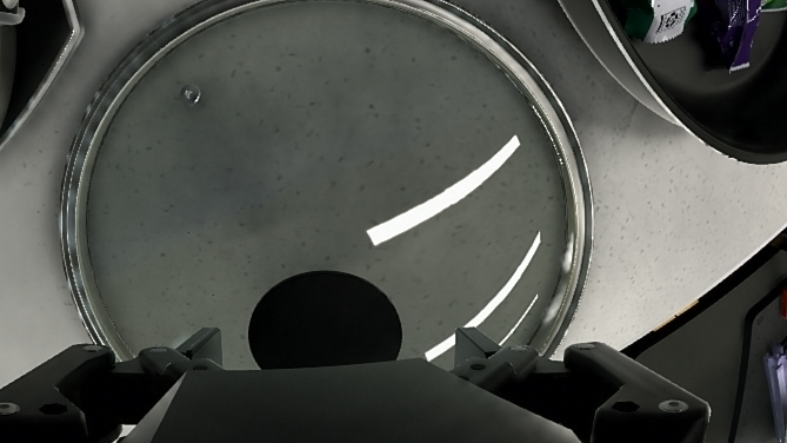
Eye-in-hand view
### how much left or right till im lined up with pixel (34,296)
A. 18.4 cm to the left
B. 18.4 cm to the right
A. 18.4 cm to the left

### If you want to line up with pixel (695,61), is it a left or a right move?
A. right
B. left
A. right

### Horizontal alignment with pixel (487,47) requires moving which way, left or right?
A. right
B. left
A. right

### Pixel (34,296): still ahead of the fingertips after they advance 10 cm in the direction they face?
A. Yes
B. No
B. No

